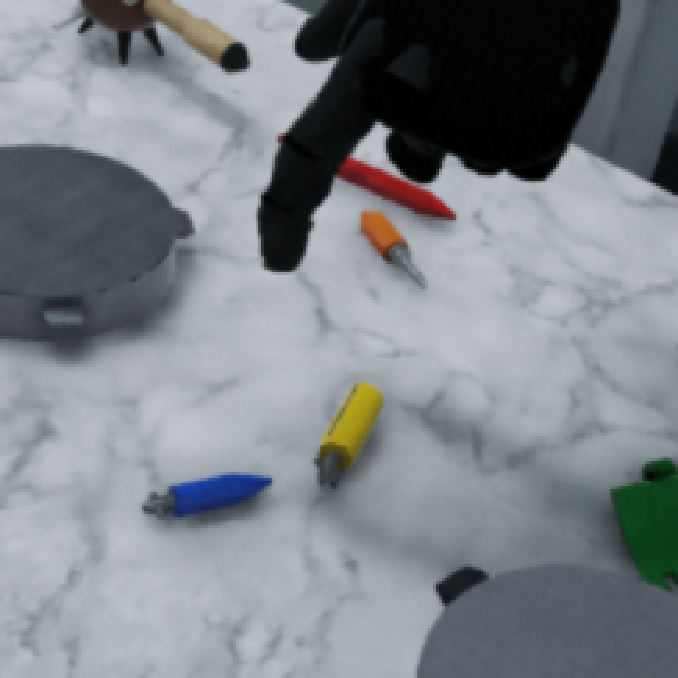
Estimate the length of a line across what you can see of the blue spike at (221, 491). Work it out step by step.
Physical size ≈ 5.7 cm
Edges: (141, 507), (272, 481)
Apparent size = √((272 − 141)² + (507 − 481)²) = 134 px
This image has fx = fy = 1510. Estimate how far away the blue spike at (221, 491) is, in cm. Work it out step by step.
Depth = focal length × physical size / apparent size = 1510 × 5.7 / 134 = 64.2 cm
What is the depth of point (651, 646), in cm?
54.0
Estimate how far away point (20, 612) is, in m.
0.572
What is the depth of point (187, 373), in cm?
70.0
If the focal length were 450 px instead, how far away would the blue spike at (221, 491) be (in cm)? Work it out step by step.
Depth = focal length × physical size / apparent size = 450 × 5.7 / 134 = 19.1 cm
